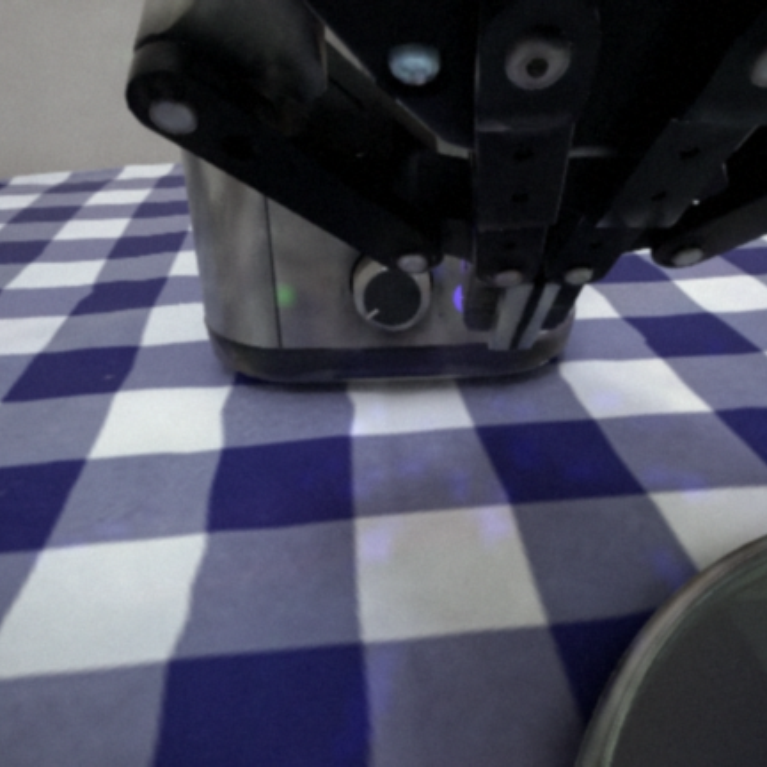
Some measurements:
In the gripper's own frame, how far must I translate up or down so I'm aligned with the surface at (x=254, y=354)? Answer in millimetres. 16 up
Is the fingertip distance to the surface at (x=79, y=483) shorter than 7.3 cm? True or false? False
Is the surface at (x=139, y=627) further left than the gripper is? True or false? True
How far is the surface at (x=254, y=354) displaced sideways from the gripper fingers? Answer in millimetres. 80 to the left
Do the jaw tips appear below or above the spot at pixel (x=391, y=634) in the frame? Above
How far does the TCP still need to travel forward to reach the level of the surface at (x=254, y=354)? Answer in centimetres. 6.6
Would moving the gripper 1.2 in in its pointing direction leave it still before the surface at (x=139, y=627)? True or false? False
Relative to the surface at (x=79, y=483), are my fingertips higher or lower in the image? Higher
